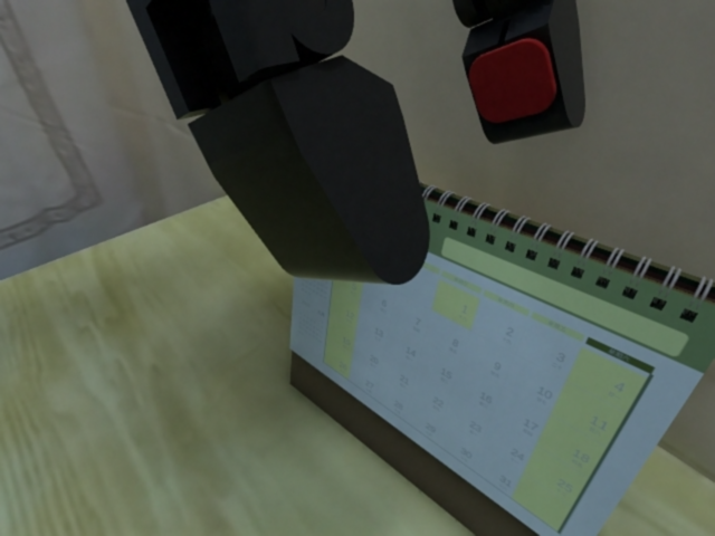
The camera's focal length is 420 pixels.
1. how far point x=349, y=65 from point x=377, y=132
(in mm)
15 mm.
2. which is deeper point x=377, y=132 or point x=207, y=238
Point x=207, y=238.
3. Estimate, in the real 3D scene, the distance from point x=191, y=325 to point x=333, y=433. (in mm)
161 mm.
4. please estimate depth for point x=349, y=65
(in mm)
90 mm.
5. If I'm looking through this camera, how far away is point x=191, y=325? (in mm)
357 mm.
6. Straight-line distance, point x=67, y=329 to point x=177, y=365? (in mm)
116 mm.
